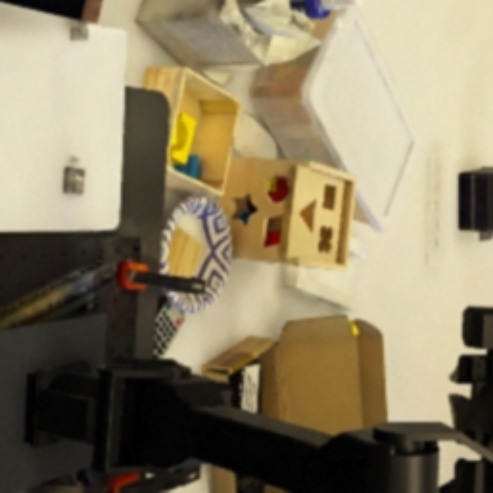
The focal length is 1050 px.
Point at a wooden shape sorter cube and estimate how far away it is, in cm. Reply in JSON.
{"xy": [307, 236], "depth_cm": 143.2}
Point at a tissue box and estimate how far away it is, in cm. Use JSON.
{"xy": [202, 20], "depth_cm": 126.2}
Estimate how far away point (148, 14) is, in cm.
130.4
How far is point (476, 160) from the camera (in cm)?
232.6
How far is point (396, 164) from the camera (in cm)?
170.2
